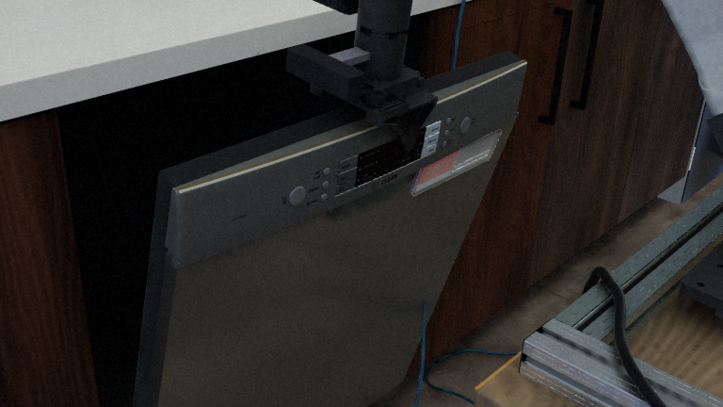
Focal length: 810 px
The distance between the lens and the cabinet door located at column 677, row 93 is 7 feet.
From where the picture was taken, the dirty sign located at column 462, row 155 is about 4 feet away.
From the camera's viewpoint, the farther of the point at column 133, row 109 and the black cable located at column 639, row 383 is the point at column 133, row 109.
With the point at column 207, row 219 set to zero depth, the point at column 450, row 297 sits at 3 feet.
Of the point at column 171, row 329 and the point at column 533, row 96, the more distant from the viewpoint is the point at column 533, row 96.
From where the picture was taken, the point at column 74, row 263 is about 3 feet away.
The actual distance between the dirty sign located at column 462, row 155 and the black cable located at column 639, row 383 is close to 2 feet.
